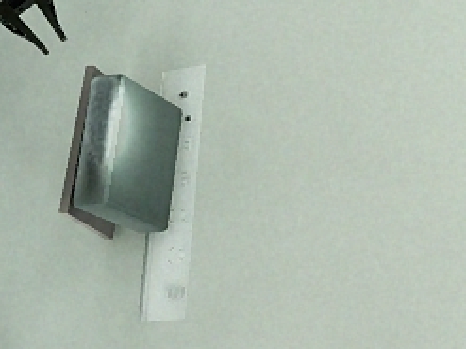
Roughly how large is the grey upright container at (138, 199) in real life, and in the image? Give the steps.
Physical size ≈ 16.0 cm
Edge pixels: (118, 224), (140, 85)
Size in the image = √((140 − 118)² + (224 − 85)²) = 141 px
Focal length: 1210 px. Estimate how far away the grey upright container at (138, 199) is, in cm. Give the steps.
Distance = focal length × physical size ÷ size in the image = 1210 × 16.0 ÷ 141 = 137.3 cm
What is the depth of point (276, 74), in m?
1.42
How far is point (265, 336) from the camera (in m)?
1.30
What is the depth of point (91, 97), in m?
1.38
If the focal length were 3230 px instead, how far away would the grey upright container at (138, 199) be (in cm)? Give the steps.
Distance = focal length × physical size ÷ size in the image = 3230 × 16.0 ÷ 141 = 366.5 cm
